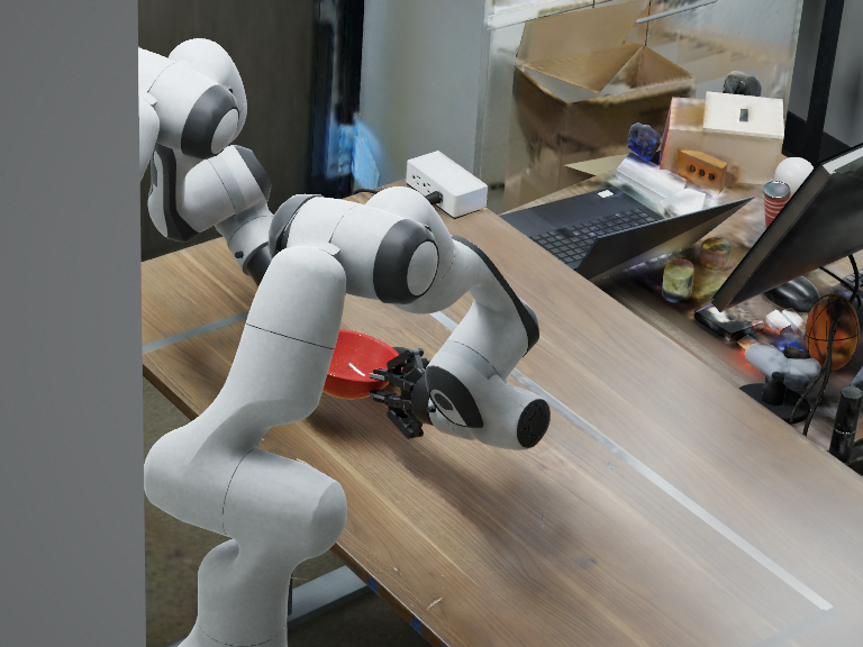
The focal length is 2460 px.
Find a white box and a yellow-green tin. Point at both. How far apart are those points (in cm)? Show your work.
White box: pixel (454, 182), depth ~ 417.0 cm
Yellow-green tin: pixel (678, 271), depth ~ 421.3 cm
Offset in the image plane ~ 41.1 cm
Depth offset = 421.3 - 417.0 = 4.3 cm
Total distance = sqrt(offset in the image plane**2 + depth offset**2) = sqrt(41.1**2 + 4.3**2) = 41.3 cm
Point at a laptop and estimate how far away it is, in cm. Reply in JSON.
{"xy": [594, 231], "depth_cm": 437.6}
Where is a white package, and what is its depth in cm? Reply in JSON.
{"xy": [639, 171], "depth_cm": 457.1}
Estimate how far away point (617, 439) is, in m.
3.655
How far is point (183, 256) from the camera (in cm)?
401.4
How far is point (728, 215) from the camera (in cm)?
426.0
